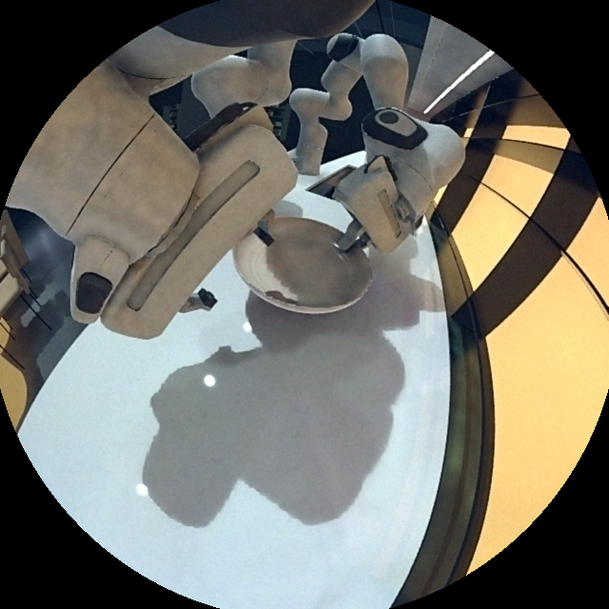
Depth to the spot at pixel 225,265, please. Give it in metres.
0.358
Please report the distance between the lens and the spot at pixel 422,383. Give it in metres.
0.286
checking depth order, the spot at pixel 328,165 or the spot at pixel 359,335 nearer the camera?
spot at pixel 359,335
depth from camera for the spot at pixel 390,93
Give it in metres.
0.284
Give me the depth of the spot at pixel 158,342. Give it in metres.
0.243
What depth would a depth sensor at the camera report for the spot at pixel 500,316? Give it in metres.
0.338
